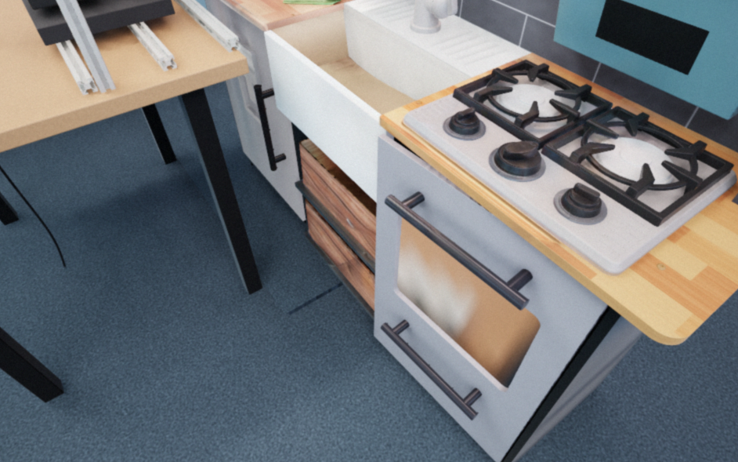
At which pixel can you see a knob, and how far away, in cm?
(520, 152), 47.6 cm

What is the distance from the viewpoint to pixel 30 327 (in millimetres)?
1007

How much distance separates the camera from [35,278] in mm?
1097

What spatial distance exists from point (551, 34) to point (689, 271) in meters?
0.405

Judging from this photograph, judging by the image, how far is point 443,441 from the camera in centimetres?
84.4

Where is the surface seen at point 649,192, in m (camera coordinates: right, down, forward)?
(0.288, -0.039, 0.467)

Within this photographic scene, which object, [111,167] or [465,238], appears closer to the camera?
[465,238]

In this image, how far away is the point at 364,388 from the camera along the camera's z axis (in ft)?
2.990

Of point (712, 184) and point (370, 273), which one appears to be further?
point (370, 273)

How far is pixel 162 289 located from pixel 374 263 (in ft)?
1.768

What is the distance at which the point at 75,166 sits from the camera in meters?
1.382

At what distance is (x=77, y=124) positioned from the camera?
1.976 feet

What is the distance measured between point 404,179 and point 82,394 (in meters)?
0.795

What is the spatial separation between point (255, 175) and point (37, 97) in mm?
748

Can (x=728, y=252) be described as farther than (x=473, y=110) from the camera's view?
No

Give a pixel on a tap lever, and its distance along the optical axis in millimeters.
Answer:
[441,5], 695 millimeters

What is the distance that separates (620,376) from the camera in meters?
0.928

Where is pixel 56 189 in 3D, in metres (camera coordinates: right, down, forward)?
(-0.902, -0.120, 1.313)

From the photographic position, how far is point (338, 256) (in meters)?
1.045
